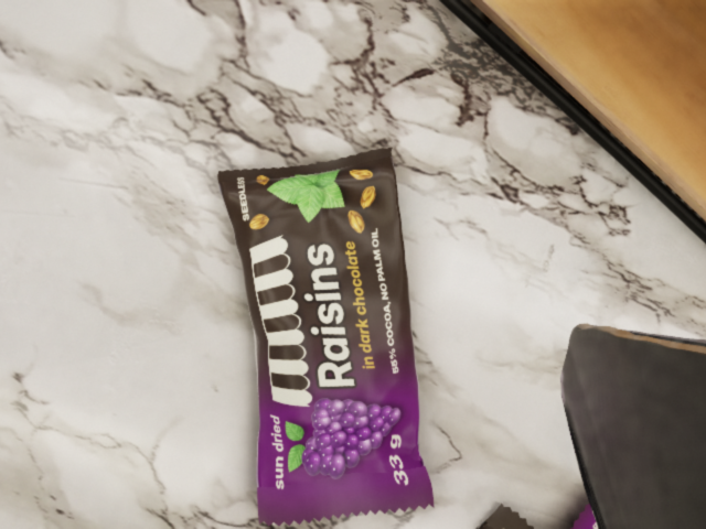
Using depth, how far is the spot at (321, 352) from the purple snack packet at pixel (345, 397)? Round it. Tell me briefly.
It comes to 0.02 metres.
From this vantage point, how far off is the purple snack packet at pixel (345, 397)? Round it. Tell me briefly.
Somewhere near 0.25 metres.
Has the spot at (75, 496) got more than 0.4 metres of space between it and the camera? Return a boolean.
false
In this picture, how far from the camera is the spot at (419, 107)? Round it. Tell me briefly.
0.26 metres.
